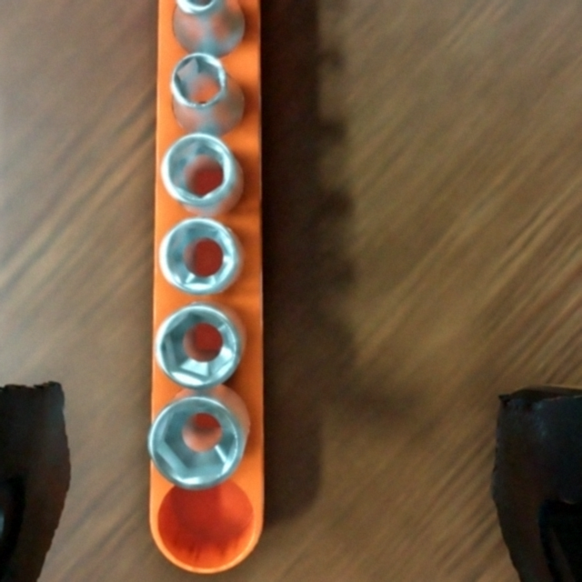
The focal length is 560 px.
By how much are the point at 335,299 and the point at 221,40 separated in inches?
1.89

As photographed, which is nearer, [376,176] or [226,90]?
[226,90]

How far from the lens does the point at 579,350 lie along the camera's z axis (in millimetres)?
105

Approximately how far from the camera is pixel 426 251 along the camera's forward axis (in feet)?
0.340

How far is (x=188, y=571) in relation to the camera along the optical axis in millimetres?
105

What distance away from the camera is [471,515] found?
10.6cm

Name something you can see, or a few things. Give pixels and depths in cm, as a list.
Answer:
- steel socket (215, 456): 8.7 cm

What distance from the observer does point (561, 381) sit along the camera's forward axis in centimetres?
10.5

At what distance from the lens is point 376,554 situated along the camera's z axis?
10.6 centimetres

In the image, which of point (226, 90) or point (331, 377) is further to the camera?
point (331, 377)

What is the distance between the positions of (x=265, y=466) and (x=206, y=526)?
0.015m

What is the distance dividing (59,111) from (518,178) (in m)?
0.085

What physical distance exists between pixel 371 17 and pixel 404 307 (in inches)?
2.11

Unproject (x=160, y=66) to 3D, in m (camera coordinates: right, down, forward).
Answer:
(-0.021, -0.036, 0.090)

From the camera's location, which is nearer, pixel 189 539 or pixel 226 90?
pixel 226 90

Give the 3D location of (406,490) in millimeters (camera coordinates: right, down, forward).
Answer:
(22, 38, 105)

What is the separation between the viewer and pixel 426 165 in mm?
103

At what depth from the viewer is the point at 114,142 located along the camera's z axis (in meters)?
0.102
